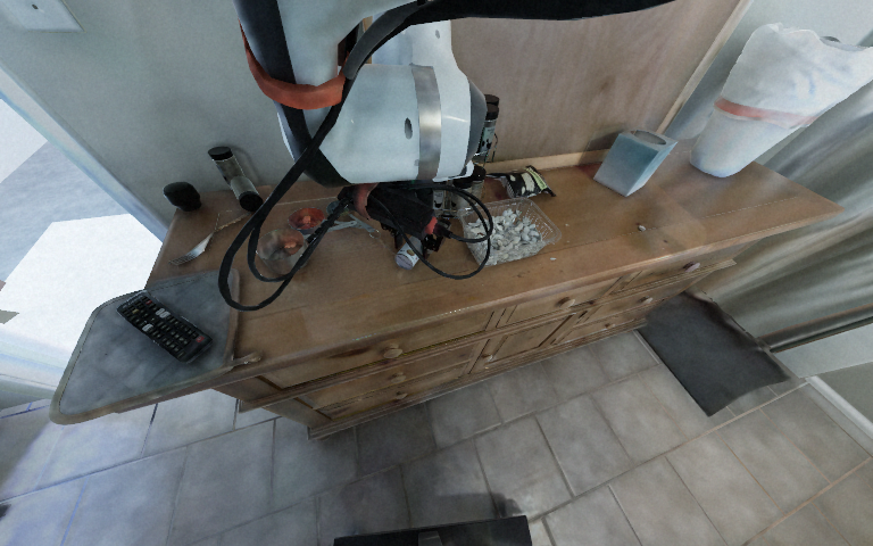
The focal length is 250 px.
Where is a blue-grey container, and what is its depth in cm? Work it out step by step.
Pixel: (639, 143)
Edge pixels: (611, 146), (654, 171)
Apparent size = √((654 - 611)² + (171 - 146)²) = 50 px
Physical size ≈ 13.8 cm
Depth = focal length · physical size / apparent size = 250 · 13.8 / 50 = 69.0 cm
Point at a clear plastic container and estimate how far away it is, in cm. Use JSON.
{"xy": [531, 207], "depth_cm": 56.6}
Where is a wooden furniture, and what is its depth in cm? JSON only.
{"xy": [587, 330], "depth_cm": 115.7}
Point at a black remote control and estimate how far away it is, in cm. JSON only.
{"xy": [156, 316], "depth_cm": 38.2}
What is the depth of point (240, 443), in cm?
102.1
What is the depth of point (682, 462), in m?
1.08
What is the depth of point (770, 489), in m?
1.05
